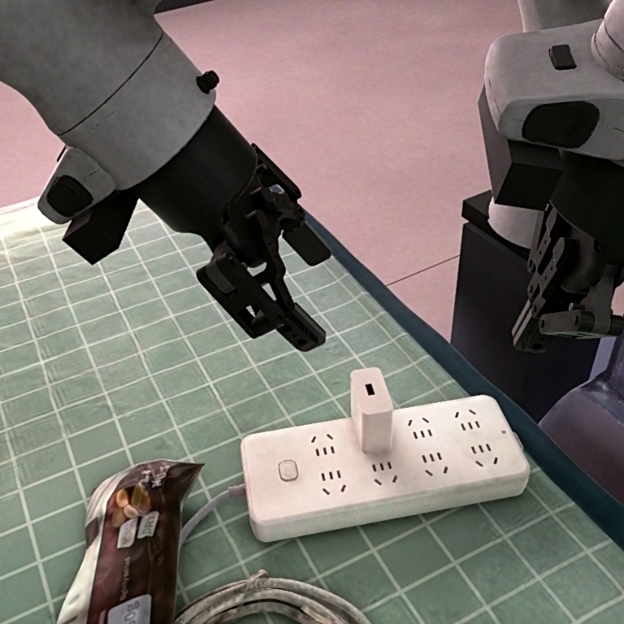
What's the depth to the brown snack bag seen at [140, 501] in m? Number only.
0.552
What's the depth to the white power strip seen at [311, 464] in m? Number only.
0.575
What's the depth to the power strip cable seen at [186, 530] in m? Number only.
0.561
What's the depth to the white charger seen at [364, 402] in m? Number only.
0.558
